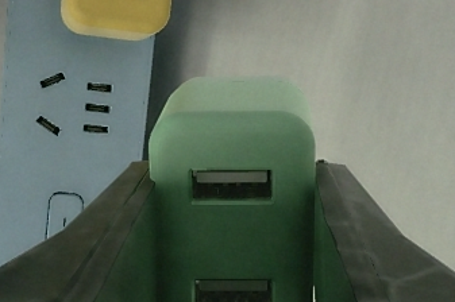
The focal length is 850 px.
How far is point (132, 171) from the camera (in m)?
0.138
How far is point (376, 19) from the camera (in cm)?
23.9
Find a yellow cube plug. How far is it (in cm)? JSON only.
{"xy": [137, 4], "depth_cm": 21.3}
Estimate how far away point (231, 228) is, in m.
0.133
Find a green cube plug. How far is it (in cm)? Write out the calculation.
Location: (207, 251)
Edge pixels: (155, 215), (314, 215)
Apparent size = 314 - 155 = 159 px
Actual size ≈ 2.5 cm
Depth = focal length · actual size / apparent size = 850 · 2.5 / 159 = 13.4 cm
